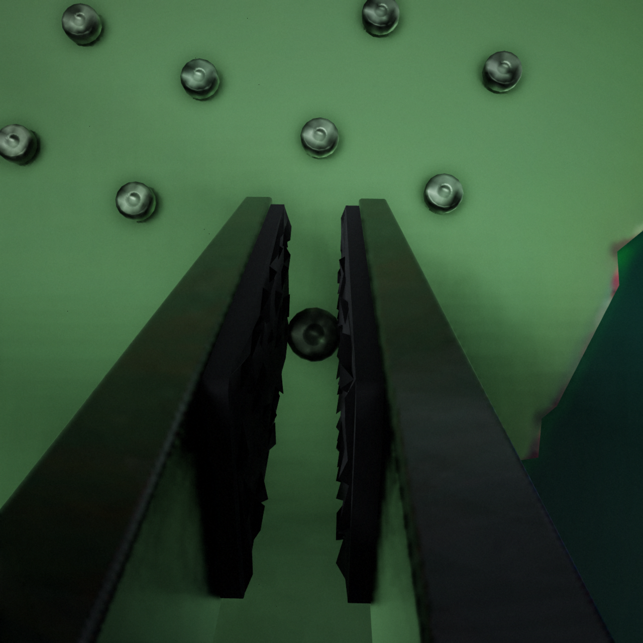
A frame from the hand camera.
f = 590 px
depth to the small round metallic knob at pixel (x=320, y=339)	3.7 inches
viewer distance to the spot at (x=10, y=80)	5.5 inches
point-to-point distance the small round metallic knob at pixel (x=320, y=339)–the spot at (x=10, y=80)	4.2 inches
depth of the spot at (x=527, y=285)	5.3 inches
range offset the spot at (x=64, y=76) behind the spot at (x=370, y=219)	2.5 inches
